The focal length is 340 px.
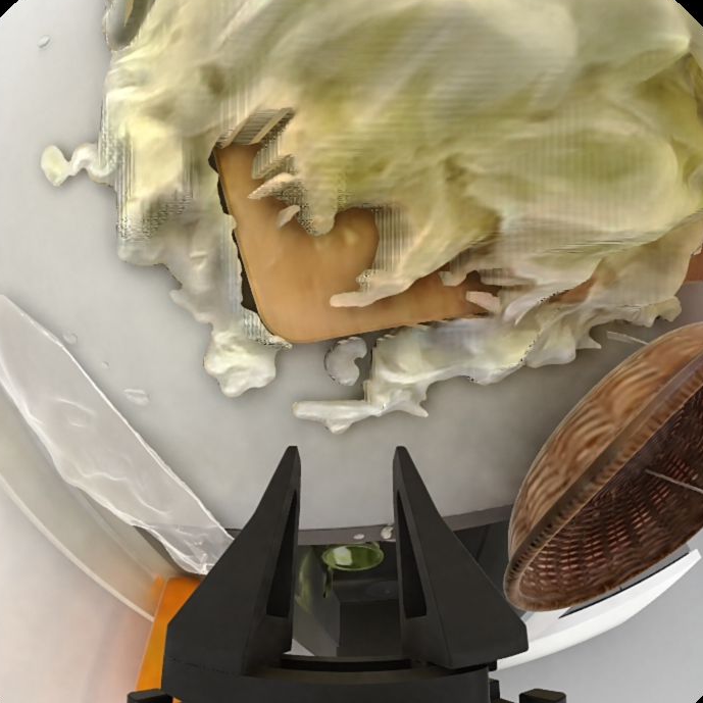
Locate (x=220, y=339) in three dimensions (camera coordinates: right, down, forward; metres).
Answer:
(-0.058, -0.006, 0.142)

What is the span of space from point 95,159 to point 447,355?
179 mm

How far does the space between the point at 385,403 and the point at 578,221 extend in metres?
0.110

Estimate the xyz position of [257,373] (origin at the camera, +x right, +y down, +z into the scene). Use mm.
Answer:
(-43, 10, 149)

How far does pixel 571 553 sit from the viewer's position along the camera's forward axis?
0.639 feet

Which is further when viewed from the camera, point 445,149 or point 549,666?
point 549,666

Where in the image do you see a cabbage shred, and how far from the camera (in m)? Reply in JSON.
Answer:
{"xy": [340, 364], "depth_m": 0.145}

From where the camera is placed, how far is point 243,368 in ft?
0.488

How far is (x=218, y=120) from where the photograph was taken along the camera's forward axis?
0.077 meters

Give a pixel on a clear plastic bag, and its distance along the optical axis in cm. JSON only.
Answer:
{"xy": [95, 463], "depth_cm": 15.7}

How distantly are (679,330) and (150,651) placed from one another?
0.454 m

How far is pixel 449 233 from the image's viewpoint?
8.6 centimetres

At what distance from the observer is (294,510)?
107mm

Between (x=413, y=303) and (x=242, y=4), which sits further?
(x=413, y=303)

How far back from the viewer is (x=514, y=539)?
0.136 meters

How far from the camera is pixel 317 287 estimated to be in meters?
0.115

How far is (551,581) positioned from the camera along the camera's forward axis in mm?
178

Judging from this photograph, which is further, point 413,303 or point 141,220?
point 413,303

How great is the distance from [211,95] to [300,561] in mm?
579
